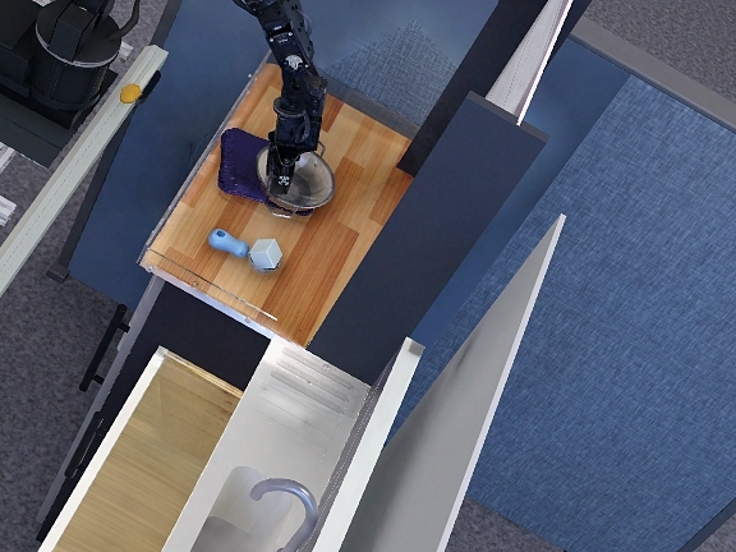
Q: Depth to the grey door seen at (123, 349), please. Tell me briefly.
A: Somewhere near 1.95 m.
Q: Check whether the distance from the camera to the spot at (718, 101) exceeds 1 m. Yes or no?
A: Yes.
Q: How far is the cupboard door seen at (93, 469) from where the picture was taken? Tell me briefly.
A: 1.78 m from the camera.
Q: What's the depth of the spot at (166, 12) in this frame? Tell me briefly.
A: About 2.15 m from the camera.
Q: Tell me which of the spot at (272, 519) and the spot at (383, 182) is more distant from the lens. Tell me briefly.
A: The spot at (383, 182) is farther.
Q: what is distance of the spot at (8, 119) to the camera
Tell me briefly.
A: That's 1.87 m.
